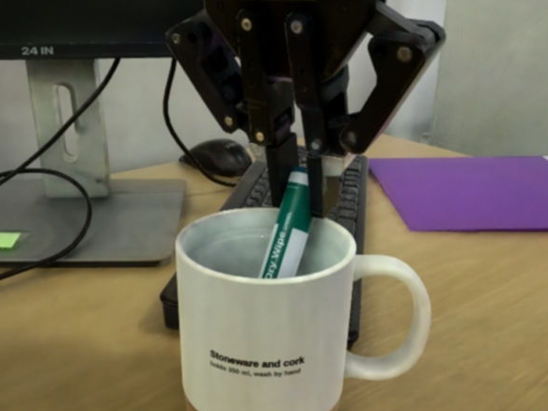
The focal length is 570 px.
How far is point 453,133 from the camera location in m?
1.055

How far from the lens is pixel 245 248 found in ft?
1.057

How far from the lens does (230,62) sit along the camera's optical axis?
0.980 ft

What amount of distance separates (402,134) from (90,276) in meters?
0.868

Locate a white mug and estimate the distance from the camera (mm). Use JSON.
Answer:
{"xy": [238, 330], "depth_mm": 249}

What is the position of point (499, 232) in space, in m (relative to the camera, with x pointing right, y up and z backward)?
(0.226, -0.028, -0.583)

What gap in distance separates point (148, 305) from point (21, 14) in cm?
26.4

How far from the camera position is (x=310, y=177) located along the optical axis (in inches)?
11.28

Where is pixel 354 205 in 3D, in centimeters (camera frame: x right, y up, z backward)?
(8.3, 0.0, -59.1)

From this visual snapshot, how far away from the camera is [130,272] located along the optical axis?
484 millimetres

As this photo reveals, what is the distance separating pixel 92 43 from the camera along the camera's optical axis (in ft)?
1.581

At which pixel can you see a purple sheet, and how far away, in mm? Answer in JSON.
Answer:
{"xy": [426, 183], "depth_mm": 704}

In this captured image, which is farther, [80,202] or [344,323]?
[80,202]

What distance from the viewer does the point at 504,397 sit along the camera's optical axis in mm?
348

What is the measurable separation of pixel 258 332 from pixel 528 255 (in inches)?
14.77

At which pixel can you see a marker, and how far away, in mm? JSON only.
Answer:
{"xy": [296, 228], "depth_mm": 295}

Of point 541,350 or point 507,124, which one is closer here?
point 541,350

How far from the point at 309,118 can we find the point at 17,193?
484 mm

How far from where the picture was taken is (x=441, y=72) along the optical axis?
3.431 feet

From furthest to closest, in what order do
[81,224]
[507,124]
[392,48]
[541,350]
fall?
[507,124] > [81,224] > [541,350] > [392,48]
